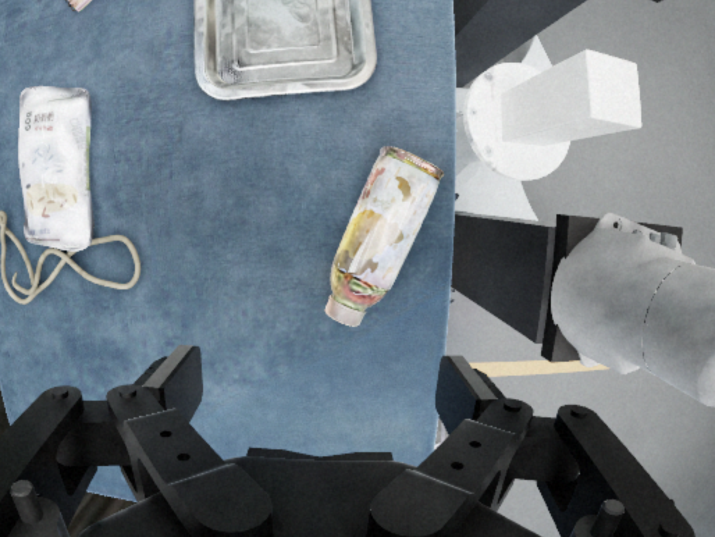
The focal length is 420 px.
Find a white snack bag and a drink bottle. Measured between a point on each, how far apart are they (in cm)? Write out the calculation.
White snack bag: pixel (68, 223), depth ≈ 39.1 cm
Drink bottle: pixel (390, 199), depth ≈ 36.3 cm
Gap in the image plane ≈ 33.4 cm
Depth gap = 39.1 - 36.3 = 2.8 cm
Distance = √(gap in the image plane² + depth gap²) = √(33.4² + 2.8²) = 33.5 cm
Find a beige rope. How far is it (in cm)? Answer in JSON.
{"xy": [32, 291], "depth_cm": 40.9}
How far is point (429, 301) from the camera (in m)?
0.442
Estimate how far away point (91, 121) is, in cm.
39.5
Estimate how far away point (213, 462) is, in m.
0.067
